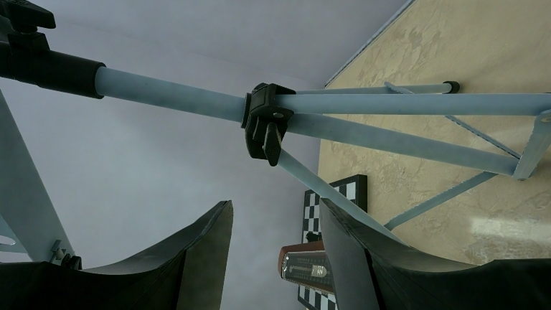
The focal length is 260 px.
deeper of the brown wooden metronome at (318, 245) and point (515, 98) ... The brown wooden metronome at (318, 245)
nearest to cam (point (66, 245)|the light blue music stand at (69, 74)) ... The light blue music stand at (69, 74)
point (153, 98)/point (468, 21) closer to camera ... Point (153, 98)
